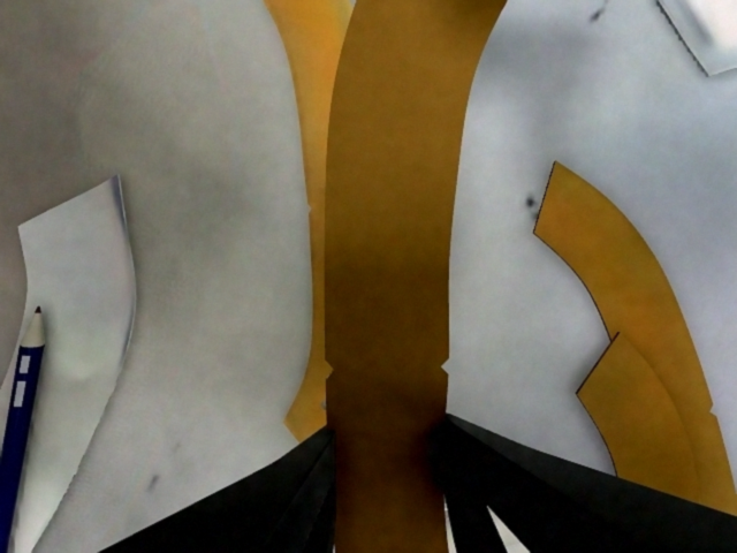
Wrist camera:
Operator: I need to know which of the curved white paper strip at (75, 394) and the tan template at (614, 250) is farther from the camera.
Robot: the curved white paper strip
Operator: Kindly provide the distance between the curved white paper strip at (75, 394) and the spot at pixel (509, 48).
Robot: 24 cm
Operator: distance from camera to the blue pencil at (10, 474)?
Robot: 14 cm
